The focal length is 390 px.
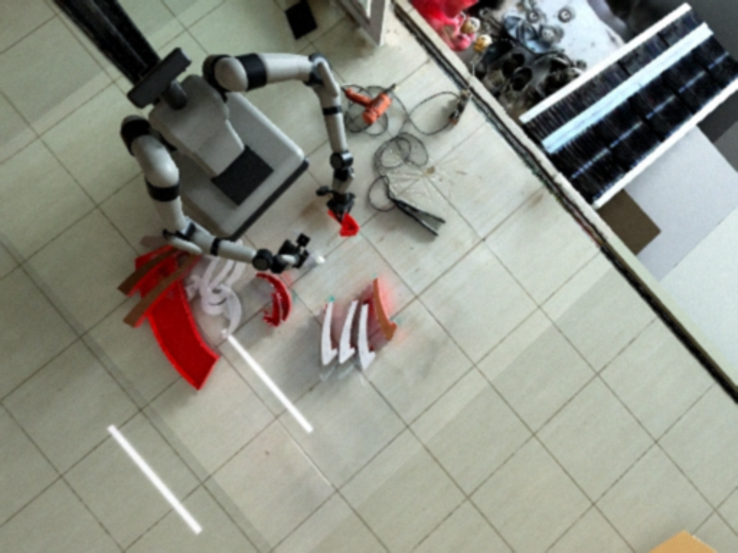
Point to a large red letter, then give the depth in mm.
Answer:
(172,333), 1628 mm

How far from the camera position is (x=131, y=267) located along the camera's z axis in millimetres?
1641

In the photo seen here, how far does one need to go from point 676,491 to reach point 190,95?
2439 millimetres

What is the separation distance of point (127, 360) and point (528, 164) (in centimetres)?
196.6

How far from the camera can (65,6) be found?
755 millimetres

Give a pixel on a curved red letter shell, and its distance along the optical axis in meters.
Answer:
(283, 293), 1.668 meters

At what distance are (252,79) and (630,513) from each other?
2.236 metres

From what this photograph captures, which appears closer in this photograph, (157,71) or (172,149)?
(157,71)

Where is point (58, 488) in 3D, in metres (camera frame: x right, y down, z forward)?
(-1.251, 0.856, 1.558)

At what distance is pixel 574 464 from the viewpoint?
1.691 m

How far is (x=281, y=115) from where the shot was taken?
68.11 inches

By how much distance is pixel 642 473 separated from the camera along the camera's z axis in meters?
1.706

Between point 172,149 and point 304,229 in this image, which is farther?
point 304,229

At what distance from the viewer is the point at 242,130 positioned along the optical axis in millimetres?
1507

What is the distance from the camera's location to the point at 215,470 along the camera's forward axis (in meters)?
1.599

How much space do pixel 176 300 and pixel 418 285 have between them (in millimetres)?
1039

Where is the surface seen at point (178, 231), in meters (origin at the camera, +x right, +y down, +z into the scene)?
(-0.613, -0.146, 1.242)

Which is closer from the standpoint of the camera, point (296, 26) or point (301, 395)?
point (301, 395)

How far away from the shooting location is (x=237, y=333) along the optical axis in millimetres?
1646
